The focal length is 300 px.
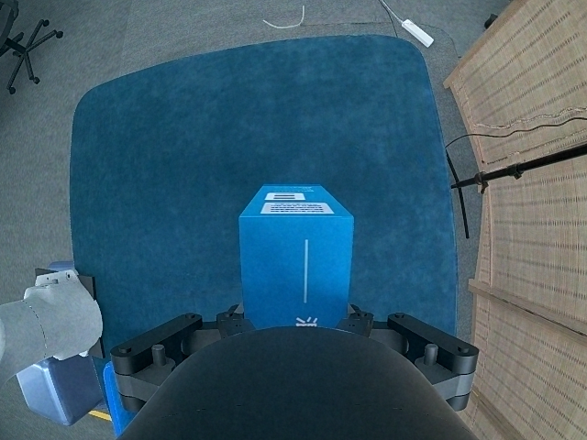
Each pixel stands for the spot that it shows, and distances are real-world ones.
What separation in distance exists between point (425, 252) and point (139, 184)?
1.587 ft

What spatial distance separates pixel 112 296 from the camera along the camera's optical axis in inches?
18.36

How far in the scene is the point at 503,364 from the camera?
0.779m

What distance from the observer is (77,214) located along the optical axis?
477 millimetres

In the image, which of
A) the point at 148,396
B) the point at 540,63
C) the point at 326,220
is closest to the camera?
the point at 148,396

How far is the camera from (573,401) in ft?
1.321

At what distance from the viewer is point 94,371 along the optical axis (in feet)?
2.024

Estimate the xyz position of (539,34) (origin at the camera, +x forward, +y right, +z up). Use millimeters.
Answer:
(478, 658, 496)

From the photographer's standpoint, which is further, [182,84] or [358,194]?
[182,84]

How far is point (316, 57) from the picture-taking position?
1.441ft

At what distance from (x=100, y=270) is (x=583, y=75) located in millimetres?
1144

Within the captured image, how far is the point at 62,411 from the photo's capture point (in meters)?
0.463

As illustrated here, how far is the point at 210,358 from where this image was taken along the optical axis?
4.8cm

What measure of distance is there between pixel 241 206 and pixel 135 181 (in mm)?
205

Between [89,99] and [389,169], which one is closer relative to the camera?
[389,169]

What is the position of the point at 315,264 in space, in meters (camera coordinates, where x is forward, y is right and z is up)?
(0.135, 0.010, -0.020)

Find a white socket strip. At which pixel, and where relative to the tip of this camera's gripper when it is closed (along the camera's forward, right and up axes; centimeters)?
(423, 38), offset (93.0, 61.0, 91.7)

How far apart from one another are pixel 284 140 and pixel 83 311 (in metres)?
0.473
